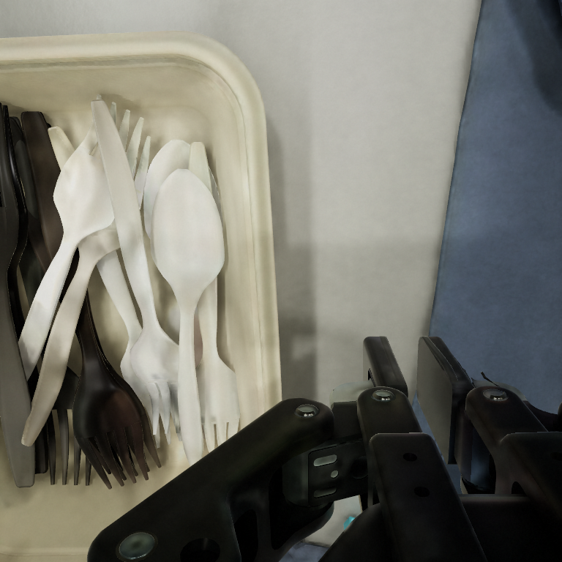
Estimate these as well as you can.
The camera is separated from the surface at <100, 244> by two hundred twenty-two millimetres.
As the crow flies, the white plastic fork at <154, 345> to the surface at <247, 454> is one hundred forty-five millimetres.
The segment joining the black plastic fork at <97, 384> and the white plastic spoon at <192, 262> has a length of seventy-two millimetres.
